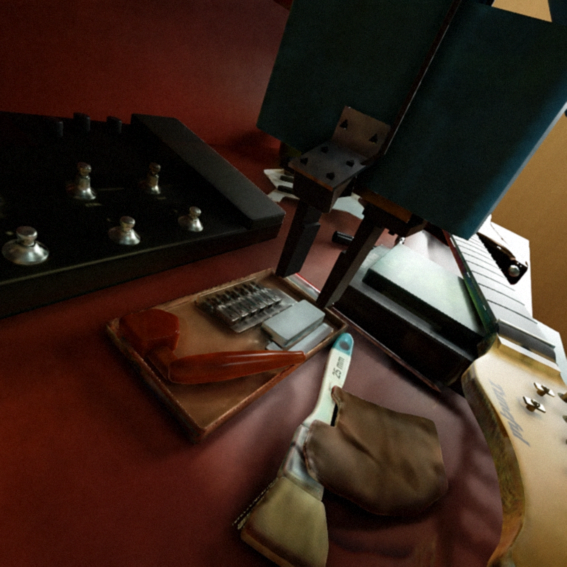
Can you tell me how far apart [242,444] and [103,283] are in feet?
0.471

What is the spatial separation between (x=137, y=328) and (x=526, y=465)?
0.207 metres

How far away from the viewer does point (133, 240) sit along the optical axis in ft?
0.848

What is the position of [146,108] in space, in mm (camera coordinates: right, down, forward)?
(-203, -260, 516)

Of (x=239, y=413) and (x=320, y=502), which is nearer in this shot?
(x=320, y=502)

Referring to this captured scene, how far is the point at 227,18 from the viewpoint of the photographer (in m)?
0.539

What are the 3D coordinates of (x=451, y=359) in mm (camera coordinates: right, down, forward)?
(137, 62, 285)

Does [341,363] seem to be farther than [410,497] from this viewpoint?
Yes

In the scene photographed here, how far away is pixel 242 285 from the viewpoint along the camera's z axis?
0.297 metres

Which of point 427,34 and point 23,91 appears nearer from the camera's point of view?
point 427,34

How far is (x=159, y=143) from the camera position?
0.388 meters

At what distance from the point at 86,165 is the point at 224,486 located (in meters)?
0.246

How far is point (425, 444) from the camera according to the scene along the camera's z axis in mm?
225

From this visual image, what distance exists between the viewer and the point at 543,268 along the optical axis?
1.366 m

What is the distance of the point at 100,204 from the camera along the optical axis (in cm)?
27.7

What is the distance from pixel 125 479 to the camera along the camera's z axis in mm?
155

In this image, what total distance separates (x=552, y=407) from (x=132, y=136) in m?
0.455

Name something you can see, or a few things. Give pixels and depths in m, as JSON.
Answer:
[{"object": "brown rag", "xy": [401, 446], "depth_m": 0.214}, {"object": "screwdriver", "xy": [423, 379], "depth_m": 0.283}, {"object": "paint brush", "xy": [286, 531], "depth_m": 0.151}, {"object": "guitar bridge", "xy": [247, 307], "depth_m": 0.269}]
